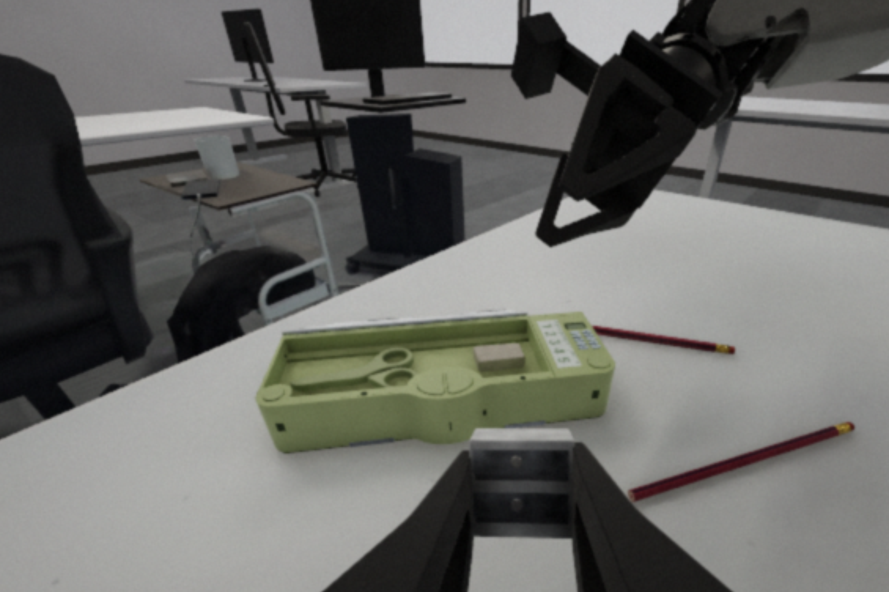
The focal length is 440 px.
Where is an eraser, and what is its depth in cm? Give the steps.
Position in the image: (499, 359)
Endpoints: (475, 359), (523, 355)
Span in the image = √((523 - 475)² + (359 - 355)²) = 48 px
True span ≈ 3.8 cm
Depth = focal length × true span / span in the image = 440 × 3.8 / 48 = 34.8 cm
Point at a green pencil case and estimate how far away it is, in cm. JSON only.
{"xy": [549, 342], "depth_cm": 34.7}
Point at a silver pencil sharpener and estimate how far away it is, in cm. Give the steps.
Position in the image: (531, 499)
Endpoints: (521, 428), (521, 536)
Span in the image = 536 - 428 = 108 px
True span ≈ 2.6 cm
Depth = focal length × true span / span in the image = 440 × 2.6 / 108 = 10.6 cm
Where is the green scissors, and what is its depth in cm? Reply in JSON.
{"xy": [381, 377], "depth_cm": 32.7}
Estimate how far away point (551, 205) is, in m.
0.305
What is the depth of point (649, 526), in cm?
7.1
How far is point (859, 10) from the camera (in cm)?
28.3
